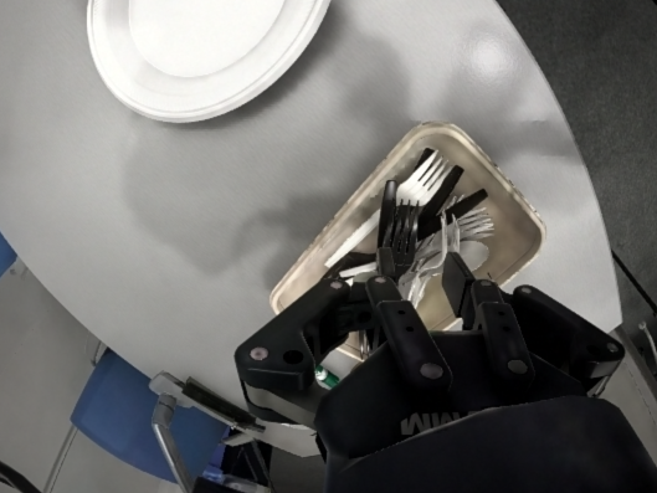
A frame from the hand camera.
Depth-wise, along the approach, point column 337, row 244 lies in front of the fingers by 0.101 m.
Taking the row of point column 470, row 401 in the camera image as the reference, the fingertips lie above it.
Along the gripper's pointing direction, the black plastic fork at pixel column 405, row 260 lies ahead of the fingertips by 0.062 m.
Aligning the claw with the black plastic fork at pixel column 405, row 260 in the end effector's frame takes 0.002 m right and 0.026 m down.
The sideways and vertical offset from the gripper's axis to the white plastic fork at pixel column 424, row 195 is 0.016 m right and 0.024 m up.
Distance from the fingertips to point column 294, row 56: 0.156 m.
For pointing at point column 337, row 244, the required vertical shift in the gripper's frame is down.
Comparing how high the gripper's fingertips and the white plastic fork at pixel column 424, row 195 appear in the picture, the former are lower.
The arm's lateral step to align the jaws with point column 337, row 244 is 0.056 m left.
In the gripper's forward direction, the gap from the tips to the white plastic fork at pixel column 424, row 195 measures 0.074 m.
